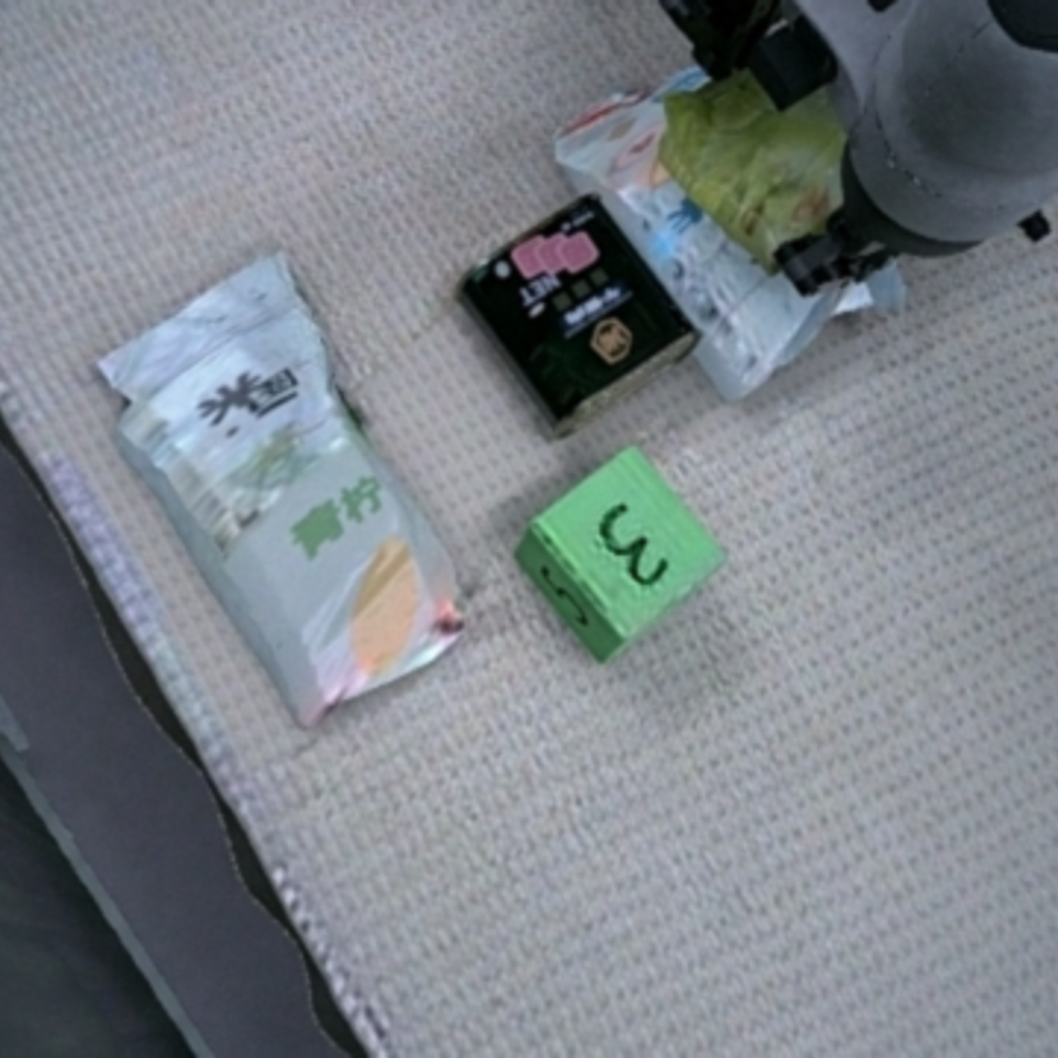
required jaw opening for the black luncheon meat tin seen at (x=621, y=336)	3.4 in
length estimate for the white snack bag seen at (x=207, y=374)	8.5 in
the green cube seen at (x=624, y=574) depth estimate	35.2 in
the white snack bag seen at (x=207, y=374) physical width	4.3 in
